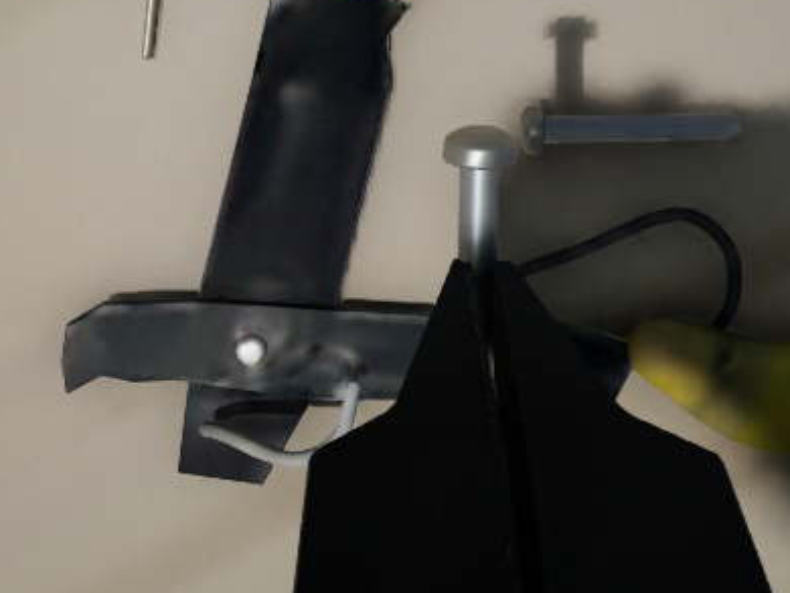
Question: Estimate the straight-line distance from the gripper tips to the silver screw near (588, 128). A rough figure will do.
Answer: 2 inches.

